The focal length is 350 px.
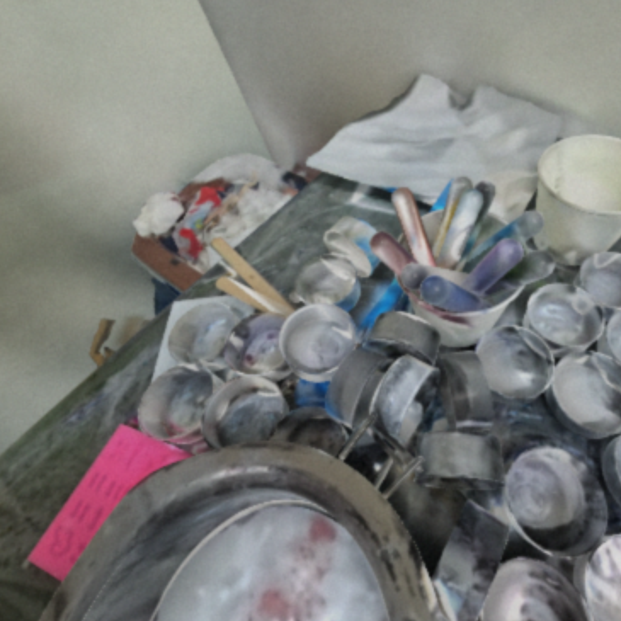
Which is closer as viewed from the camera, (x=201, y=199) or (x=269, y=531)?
(x=269, y=531)

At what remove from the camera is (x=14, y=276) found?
579mm

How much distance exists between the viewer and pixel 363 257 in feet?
0.84

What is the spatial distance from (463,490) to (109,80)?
61.3cm

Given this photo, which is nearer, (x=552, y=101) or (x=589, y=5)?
(x=589, y=5)

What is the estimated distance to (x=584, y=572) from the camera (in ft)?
0.41

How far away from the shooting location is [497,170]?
0.25 m

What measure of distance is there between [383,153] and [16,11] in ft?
1.41

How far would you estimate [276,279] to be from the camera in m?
0.27

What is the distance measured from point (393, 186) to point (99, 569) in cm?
25.3

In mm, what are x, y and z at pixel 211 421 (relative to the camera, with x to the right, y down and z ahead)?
(-45, 57, 218)

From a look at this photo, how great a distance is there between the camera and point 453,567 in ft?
0.41

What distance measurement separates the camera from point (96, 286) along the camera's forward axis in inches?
25.72

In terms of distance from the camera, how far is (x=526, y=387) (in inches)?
6.88

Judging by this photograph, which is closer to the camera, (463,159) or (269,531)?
(269,531)

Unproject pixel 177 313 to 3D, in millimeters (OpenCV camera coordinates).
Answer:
(-82, -1, 284)

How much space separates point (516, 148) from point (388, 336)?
0.739ft
